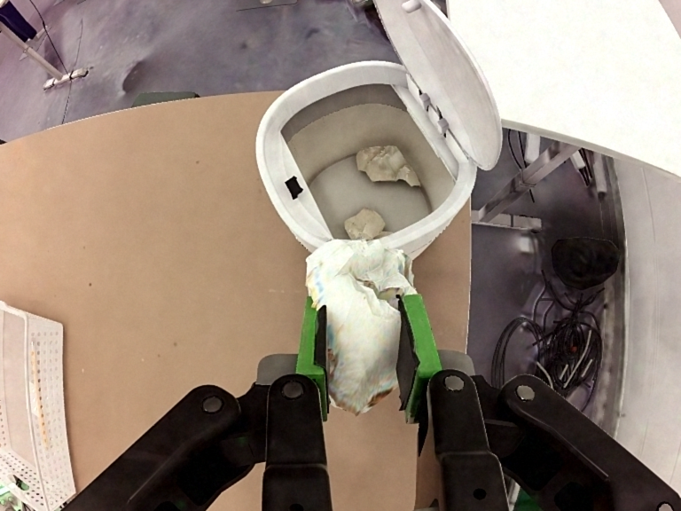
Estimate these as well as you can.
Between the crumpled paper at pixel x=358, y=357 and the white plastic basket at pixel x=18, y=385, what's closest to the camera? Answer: The crumpled paper.
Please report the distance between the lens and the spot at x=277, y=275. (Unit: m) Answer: 0.33 metres.
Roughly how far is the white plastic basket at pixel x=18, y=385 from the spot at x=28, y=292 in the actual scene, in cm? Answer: 16 centimetres.
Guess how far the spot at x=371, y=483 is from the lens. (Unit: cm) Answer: 29 centimetres.
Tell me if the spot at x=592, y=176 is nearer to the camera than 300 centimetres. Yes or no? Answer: Yes.
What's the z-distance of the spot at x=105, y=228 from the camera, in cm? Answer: 36 centimetres.
